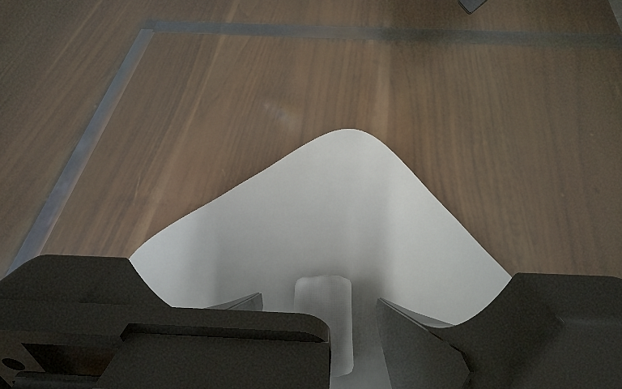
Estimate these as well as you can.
Input: Given the spot at pixel 464,136 and the spot at pixel 156,14, return the one closer to the camera.
Output: spot at pixel 464,136
Input: How much distance separates the camera from the spot at pixel 138,43, in cm? No need to be exact.
Output: 30
Input: Depth to the spot at pixel 411,43, please. Answer in cm. No need to be exact.
Output: 27
